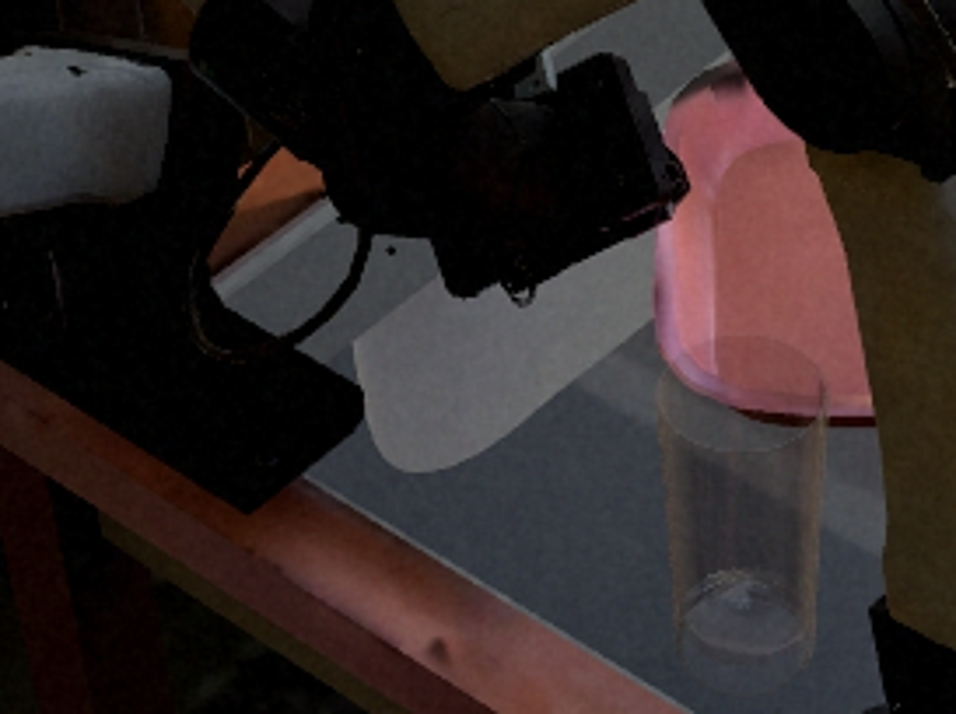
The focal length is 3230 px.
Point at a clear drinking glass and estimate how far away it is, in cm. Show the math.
Location: (716, 470)
Opposite edges: (666, 514), (819, 514)
Span in the image = 819 - 666 = 153 px
Physical span ≈ 5.7 cm
Depth = focal length · physical span / span in the image = 3230 · 5.7 / 153 = 120.3 cm
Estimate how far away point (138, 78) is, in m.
1.25
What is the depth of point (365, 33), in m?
1.11
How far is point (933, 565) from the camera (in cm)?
103.9
